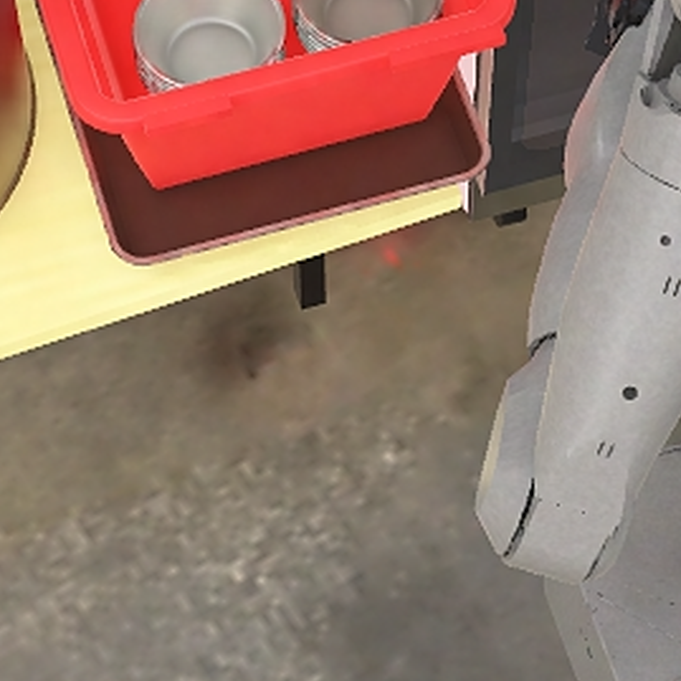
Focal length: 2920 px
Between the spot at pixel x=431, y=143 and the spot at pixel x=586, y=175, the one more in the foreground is the spot at pixel x=586, y=175.
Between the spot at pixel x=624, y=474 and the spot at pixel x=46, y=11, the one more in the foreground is the spot at pixel x=624, y=474.
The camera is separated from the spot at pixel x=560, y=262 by 2.20 m.
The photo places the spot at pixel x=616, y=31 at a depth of 2.34 m.
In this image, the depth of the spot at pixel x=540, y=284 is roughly 2.21 m.
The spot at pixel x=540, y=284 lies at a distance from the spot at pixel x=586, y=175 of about 0.10 m.
